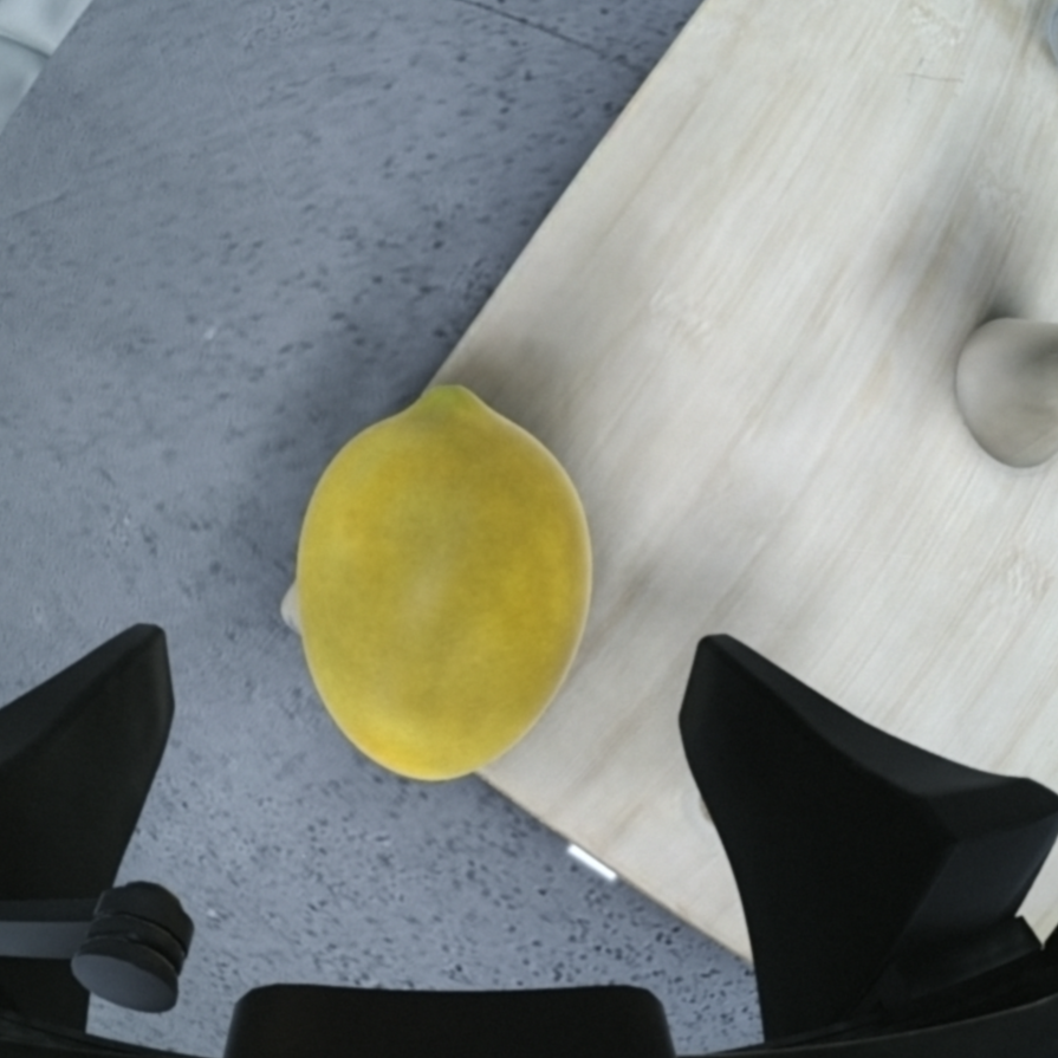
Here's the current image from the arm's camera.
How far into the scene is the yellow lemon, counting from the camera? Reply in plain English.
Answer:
Somewhere near 12.5 cm.
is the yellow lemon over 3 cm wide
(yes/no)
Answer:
yes
